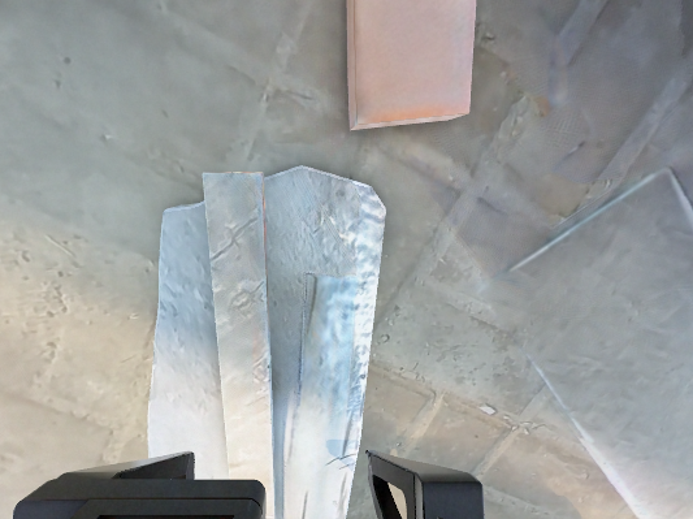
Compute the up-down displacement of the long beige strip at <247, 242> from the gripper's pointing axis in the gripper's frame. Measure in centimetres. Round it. up: 12
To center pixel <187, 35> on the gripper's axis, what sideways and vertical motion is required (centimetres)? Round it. left: 9 / up: 30
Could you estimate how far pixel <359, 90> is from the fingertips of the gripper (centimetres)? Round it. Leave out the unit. 24
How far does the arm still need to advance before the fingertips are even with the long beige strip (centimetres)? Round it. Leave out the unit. 4
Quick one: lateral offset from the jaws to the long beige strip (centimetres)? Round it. left: 3
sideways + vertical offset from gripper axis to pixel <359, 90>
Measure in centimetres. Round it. right: 5 / up: 23
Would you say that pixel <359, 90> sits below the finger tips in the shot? no
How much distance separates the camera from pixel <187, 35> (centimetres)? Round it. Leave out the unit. 26
